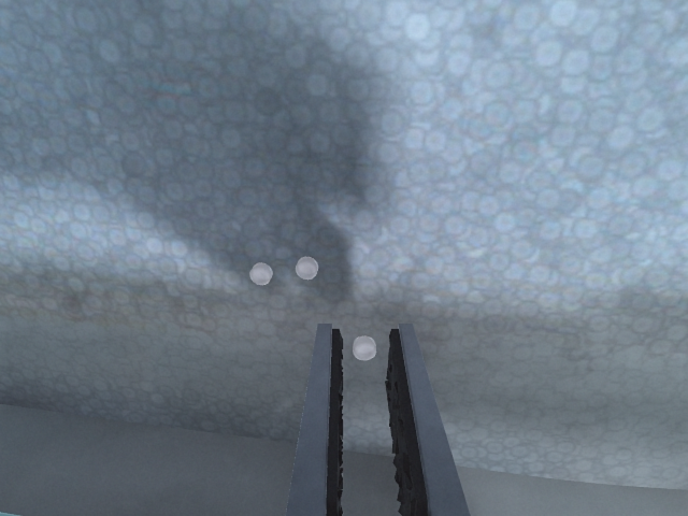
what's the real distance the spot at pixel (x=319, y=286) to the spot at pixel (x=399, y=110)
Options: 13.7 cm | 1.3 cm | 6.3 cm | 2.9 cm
6.3 cm
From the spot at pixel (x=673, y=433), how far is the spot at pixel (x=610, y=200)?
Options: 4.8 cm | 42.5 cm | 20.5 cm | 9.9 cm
9.9 cm
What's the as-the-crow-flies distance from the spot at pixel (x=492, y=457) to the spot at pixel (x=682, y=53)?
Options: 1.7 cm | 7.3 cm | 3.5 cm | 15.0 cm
15.0 cm
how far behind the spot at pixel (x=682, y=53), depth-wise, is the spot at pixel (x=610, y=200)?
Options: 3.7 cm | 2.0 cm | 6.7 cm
2.0 cm
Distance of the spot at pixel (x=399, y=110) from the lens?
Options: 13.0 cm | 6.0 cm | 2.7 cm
13.0 cm
